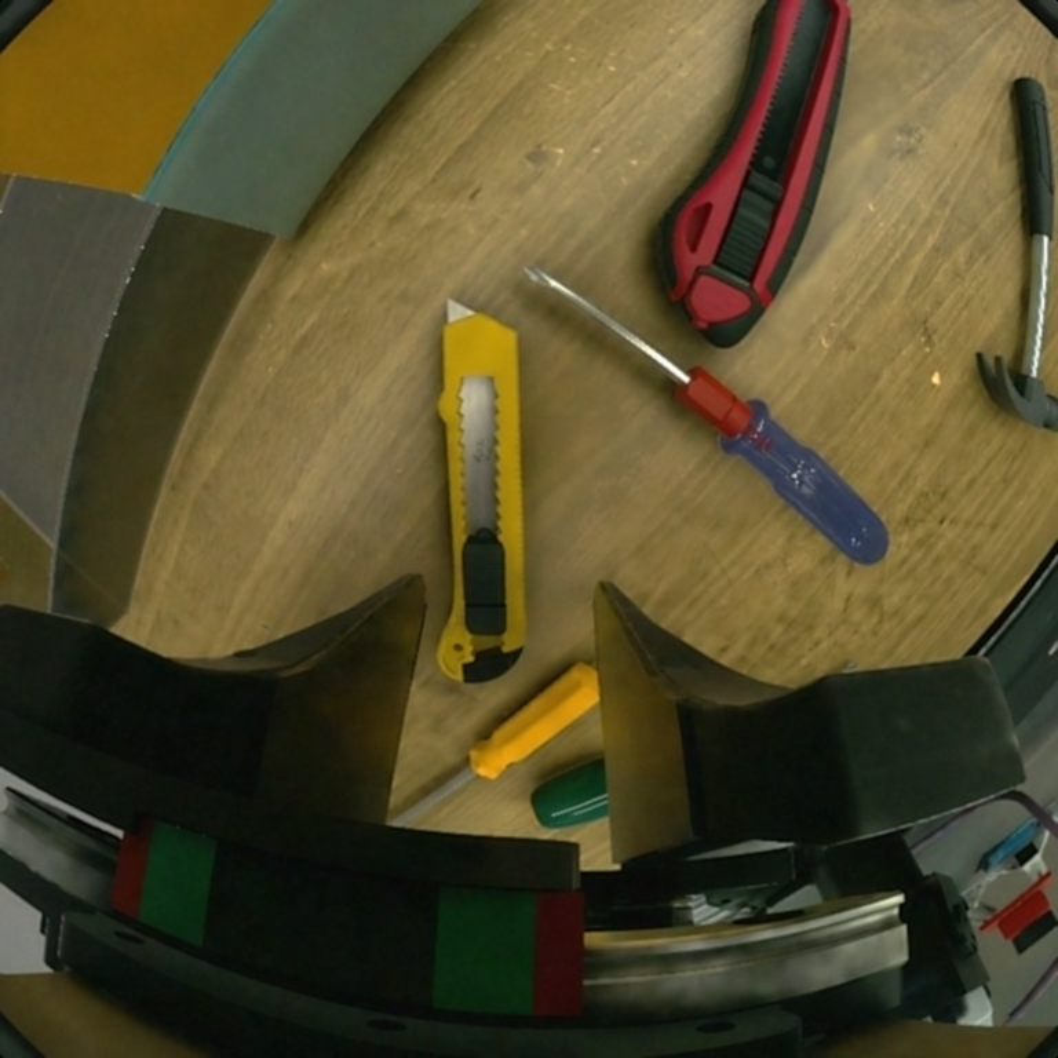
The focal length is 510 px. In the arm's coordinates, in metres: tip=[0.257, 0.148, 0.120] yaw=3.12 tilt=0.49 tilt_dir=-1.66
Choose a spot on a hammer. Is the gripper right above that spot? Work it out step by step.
Hammer: pixel (1033, 402)
Where the gripper would land: (511, 532)
Gap right in the picture ≈ 0.216 m
Gap up in the picture ≈ 0.065 m
Picture right, in the arm's axes = (cos(yaw), sin(yaw)) = (cos(3.12), sin(3.12)) = (-1.000, 0.022)
Picture up, in the arm's axes = (-sin(yaw), cos(yaw)) = (-0.022, -1.000)
Move = gap right × picture right + gap up × picture up = 0.216 × (-1.000, 0.022) + 0.065 × (-0.022, -1.000) = (-0.217, -0.060) m
Goal = tip + move = (0.257, 0.148) + (-0.217, -0.060) = (0.040, 0.088) m
Distance to move = √((-0.217)² + (-0.060)²) = 0.225 m
Lined up (within 0.02 m)? 0.225 ≥ 0.02, so no
